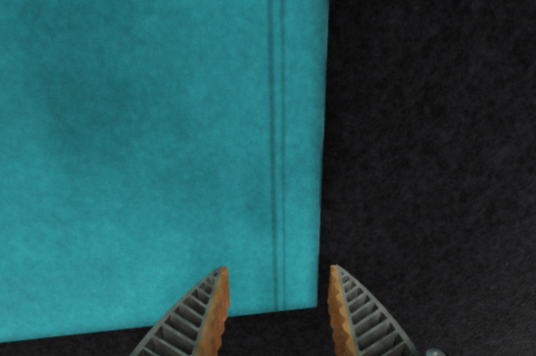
What planar move lines the claw up with the spot at (120, 51), no forward motion? 4.6 centimetres left / 7.3 centimetres up.
